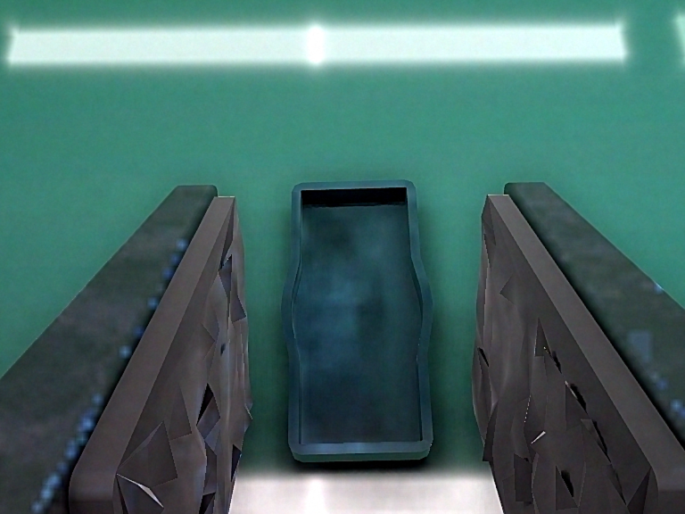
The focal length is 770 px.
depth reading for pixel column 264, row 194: 4.0 in.
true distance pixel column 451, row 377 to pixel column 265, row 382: 0.8 in.
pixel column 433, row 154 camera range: 4.1 in.
